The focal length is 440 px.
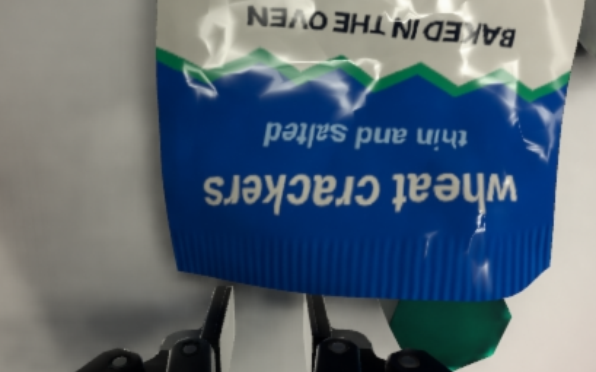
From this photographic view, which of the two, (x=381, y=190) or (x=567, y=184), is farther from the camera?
(x=567, y=184)

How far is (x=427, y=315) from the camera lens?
14.6 centimetres

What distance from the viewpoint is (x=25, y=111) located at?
0.166 metres

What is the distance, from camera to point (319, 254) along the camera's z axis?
0.460 ft

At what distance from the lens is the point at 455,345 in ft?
0.489

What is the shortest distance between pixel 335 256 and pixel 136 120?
0.308 feet

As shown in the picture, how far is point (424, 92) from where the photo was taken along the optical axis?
0.461 feet

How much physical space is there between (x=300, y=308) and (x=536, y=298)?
101 millimetres

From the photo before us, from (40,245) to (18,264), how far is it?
0.014 metres

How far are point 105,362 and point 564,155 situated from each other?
7.02 inches

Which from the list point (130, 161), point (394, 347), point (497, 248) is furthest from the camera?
point (394, 347)

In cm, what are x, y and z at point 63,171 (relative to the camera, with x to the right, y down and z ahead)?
(-9.5, -0.6, 17.2)

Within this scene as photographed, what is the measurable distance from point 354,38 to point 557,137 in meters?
0.068

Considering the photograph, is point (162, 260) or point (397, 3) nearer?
point (397, 3)

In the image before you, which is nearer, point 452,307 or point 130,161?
point 452,307

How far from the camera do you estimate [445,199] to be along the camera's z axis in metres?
0.131

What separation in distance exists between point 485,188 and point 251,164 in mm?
72

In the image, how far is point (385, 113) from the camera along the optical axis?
142mm

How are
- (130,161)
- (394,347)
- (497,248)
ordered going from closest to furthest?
(497,248) < (130,161) < (394,347)

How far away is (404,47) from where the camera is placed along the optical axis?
0.141 meters

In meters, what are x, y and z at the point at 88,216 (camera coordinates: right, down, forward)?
(-0.087, 0.013, 0.177)

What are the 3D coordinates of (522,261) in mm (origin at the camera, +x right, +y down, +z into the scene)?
(66, 22, 131)

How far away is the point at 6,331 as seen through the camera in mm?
188
